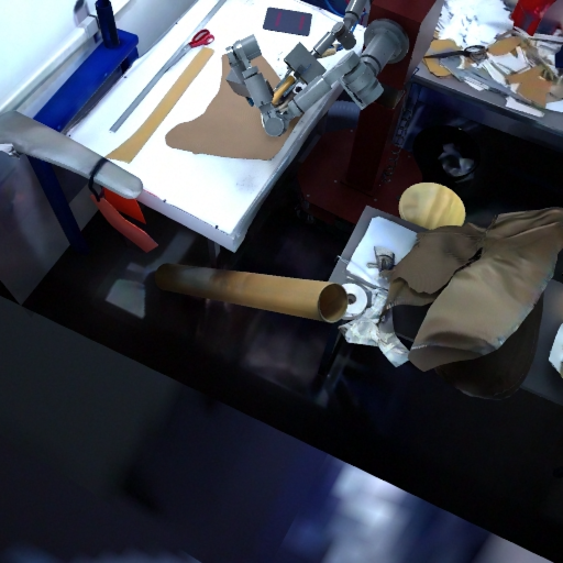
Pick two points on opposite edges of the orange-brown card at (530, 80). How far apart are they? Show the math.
Actual span ≈ 16.6 cm
Edge pixels: (515, 73), (549, 90)
Span in pixels = √((549 - 515)² + (90 - 73)²) = 38 px
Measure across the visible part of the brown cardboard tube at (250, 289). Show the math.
Actual span ≈ 13.0 cm
Edge pixels: (249, 306), (253, 272)
Span in pixels = √((253 - 249)² + (306 - 272)²) = 34 px
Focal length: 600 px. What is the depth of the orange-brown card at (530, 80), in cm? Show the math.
Distance = focal length × actual span / span in pixels = 600 × 16.6 / 38 = 262.1 cm
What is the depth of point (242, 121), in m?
2.37
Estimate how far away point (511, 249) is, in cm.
194.6
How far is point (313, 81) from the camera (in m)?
1.89
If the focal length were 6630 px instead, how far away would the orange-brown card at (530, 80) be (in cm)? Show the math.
Distance = focal length × actual span / span in pixels = 6630 × 16.6 / 38 = 2896.3 cm
